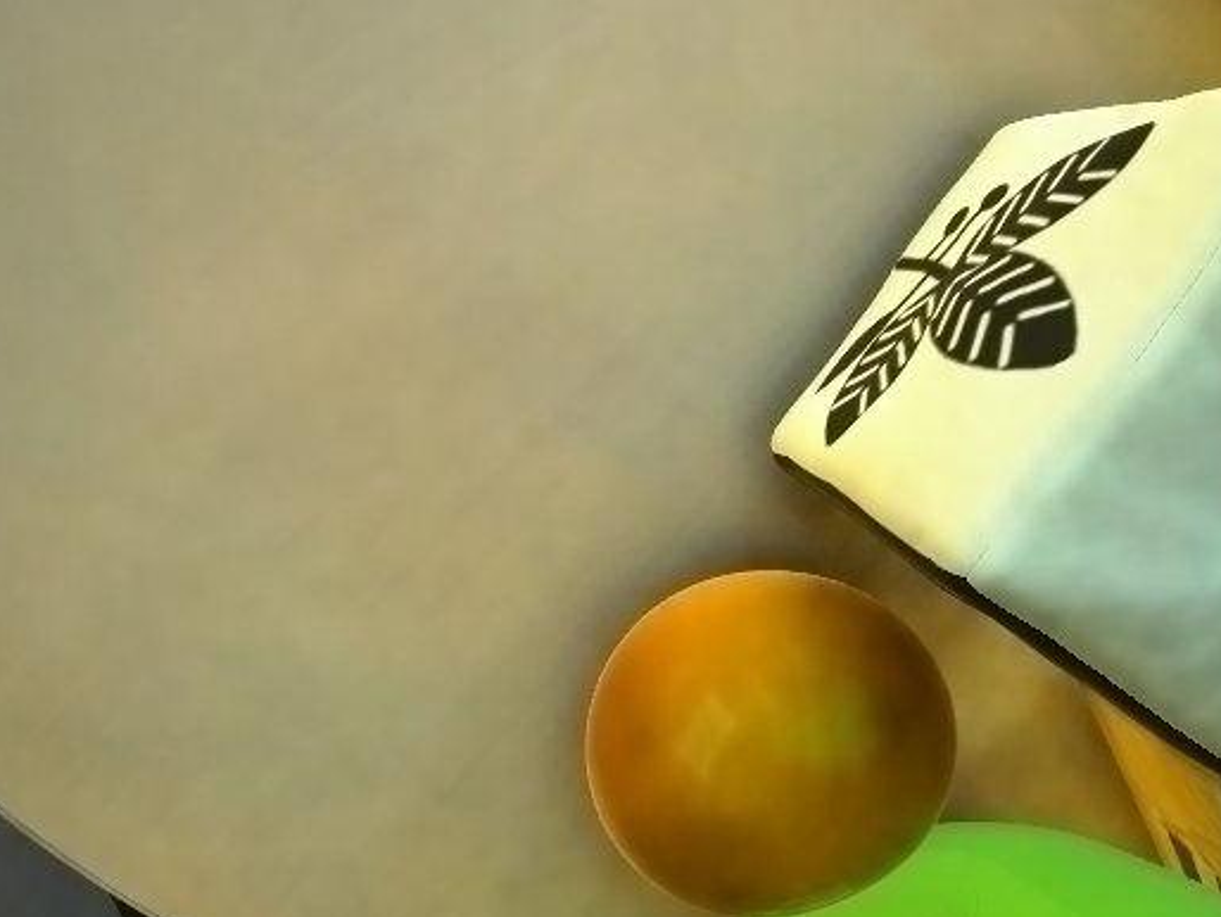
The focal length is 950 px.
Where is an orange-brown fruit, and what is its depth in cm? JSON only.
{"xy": [718, 754], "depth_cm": 13.2}
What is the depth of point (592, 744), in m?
0.149
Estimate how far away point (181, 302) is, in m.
0.127
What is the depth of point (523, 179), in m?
0.140
